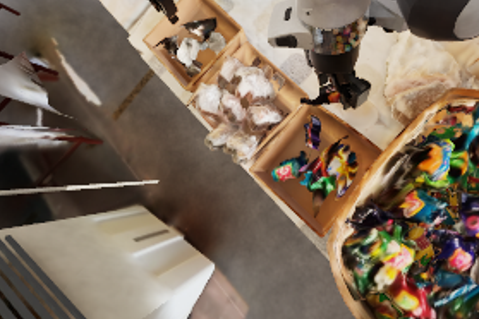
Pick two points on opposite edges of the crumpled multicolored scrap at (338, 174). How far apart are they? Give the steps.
Physical span: about 10.0 cm
Edge pixels: (321, 153), (348, 187)
Span in pixels = sqrt((348 - 321)^2 + (187 - 153)^2) = 43 px
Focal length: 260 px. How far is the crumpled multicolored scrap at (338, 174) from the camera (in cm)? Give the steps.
Depth = focal length * physical span / span in pixels = 260 * 10.0 / 43 = 60.5 cm
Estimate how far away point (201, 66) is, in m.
0.79
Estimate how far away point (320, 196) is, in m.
0.61
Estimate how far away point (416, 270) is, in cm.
51.3
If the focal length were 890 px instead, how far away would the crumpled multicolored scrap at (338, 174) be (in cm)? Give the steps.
Depth = focal length * physical span / span in pixels = 890 * 10.0 / 43 = 207.0 cm
